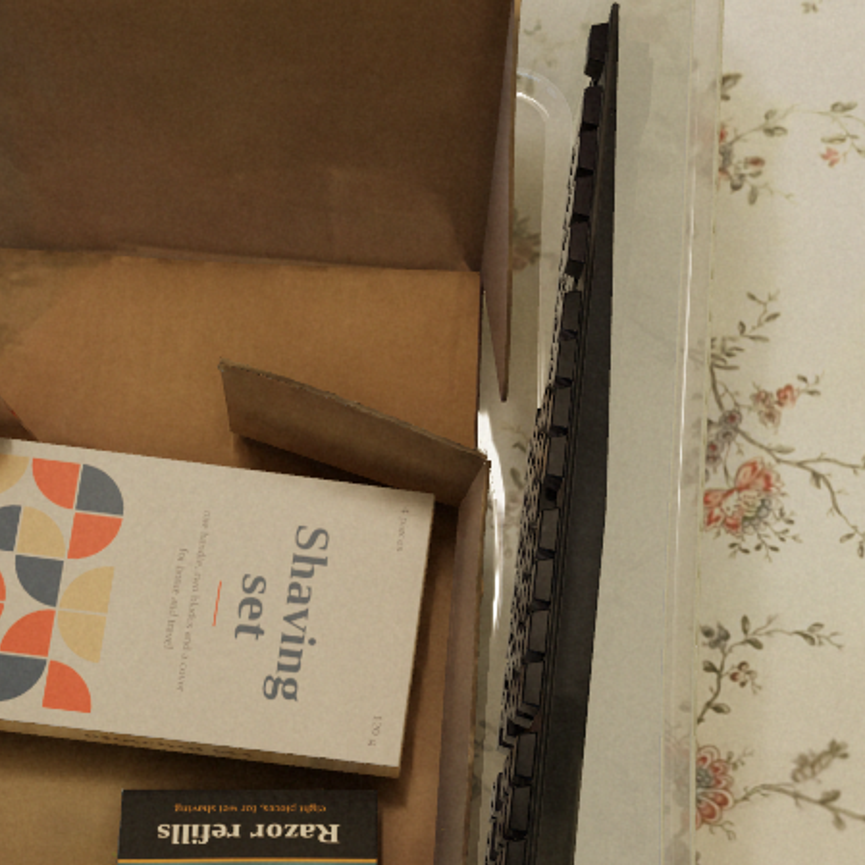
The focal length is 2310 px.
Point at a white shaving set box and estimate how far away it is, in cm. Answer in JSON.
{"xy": [230, 663], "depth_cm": 89.3}
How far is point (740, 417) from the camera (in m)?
0.964
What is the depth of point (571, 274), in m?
0.876
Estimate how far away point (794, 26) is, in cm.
101.4
